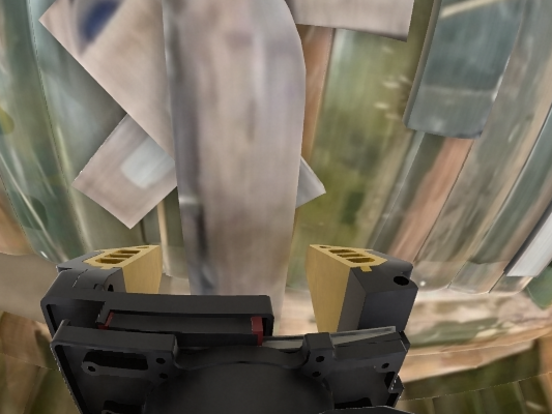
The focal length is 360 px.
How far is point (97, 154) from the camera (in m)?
0.177
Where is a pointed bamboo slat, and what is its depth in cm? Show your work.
Location: (216, 122)
Opposite edges: (169, 114), (305, 105)
Size in the image = sqrt((305 - 169)^2 + (114 - 105)^2) = 136 px
Real size: about 5.6 cm
Distance = focal length * real size / size in the image = 360 * 5.6 / 136 = 14.8 cm
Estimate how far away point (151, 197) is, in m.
0.191
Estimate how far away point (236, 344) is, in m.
0.087
